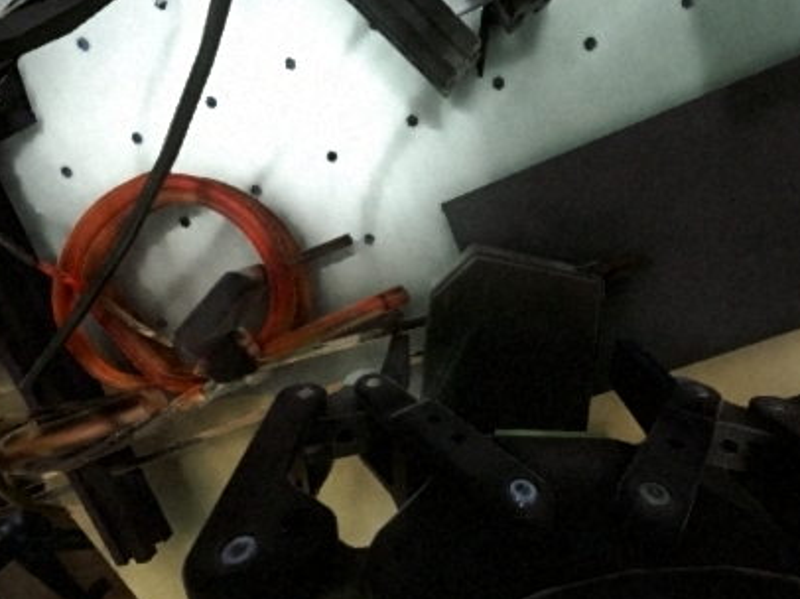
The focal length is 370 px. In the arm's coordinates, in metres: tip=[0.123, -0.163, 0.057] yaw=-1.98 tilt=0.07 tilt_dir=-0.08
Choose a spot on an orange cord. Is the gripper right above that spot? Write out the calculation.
Orange cord: at (209, 196)
Going straight down, the gripper lands at: (502, 334)
Offset right in the picture: about -0.131 m
Offset up in the picture: about 0.061 m
Picture right, in the arm's axes = (cos(yaw), sin(yaw)) = (cos(-1.98), sin(-1.98)) = (-0.398, -0.917)
Picture up, in the arm's axes = (-sin(yaw), cos(yaw)) = (0.917, -0.398)
Move = offset right * picture right + offset up * picture up = -0.131 * (-0.398, -0.917) + 0.061 * (0.917, -0.398) = (0.108, 0.096) m
New position = tip + move = (0.123, -0.163) + (0.108, 0.096) = (0.231, -0.067) m
Length of the move = sqrt(0.108^2 + 0.096^2) = 0.144 m
Lined up (within 0.02 m)? 0.144 >= 0.02, so no
